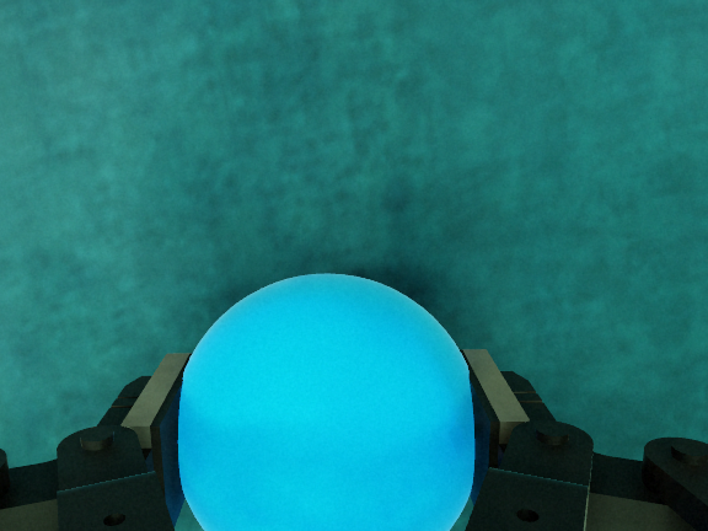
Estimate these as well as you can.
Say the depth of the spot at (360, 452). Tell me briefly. Close to 0.11 m.
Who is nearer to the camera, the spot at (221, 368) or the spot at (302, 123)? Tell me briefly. Closer: the spot at (221, 368)
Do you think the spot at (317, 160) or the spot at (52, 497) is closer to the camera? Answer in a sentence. The spot at (52, 497) is nearer the lens.
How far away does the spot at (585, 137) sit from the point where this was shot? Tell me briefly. Estimated at 0.16 m.
